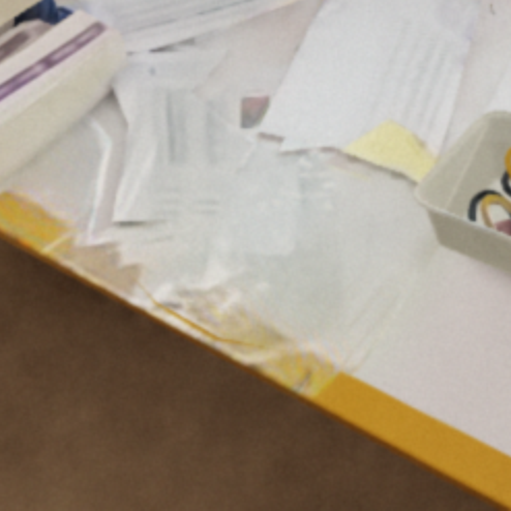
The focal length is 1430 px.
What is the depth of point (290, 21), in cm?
191.9
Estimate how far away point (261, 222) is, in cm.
168.8
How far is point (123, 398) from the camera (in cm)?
229.9
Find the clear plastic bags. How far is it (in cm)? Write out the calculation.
Pixel: (303, 249)
Edge pixels: (161, 305), (368, 217)
Size in pixels = √((368 - 161)² + (305 - 217)²) = 225 px
Physical size ≈ 26.0 cm
Depth = focal length · physical size / size in pixels = 1430 · 26.0 / 225 = 165.2 cm
